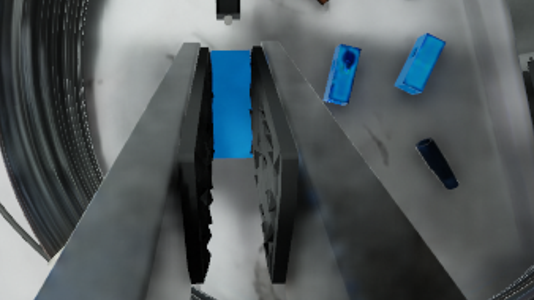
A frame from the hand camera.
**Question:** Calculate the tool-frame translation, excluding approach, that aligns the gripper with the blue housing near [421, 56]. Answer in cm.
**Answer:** Right 8.8 centimeters and down 1.4 centimeters.

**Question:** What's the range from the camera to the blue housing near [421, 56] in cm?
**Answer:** ~14.9 centimeters.

